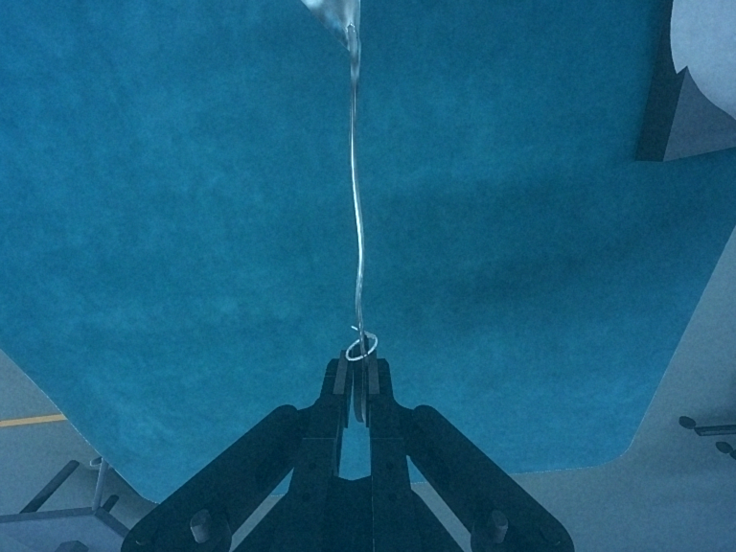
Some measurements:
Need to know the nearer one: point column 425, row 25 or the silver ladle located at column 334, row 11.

silver ladle located at column 334, row 11

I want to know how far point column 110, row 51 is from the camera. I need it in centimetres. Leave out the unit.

16.3

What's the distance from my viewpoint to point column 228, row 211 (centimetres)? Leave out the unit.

20.6

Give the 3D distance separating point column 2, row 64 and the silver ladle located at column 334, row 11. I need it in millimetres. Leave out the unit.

267

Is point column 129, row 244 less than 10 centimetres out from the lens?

No

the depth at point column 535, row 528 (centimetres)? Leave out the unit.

7.5

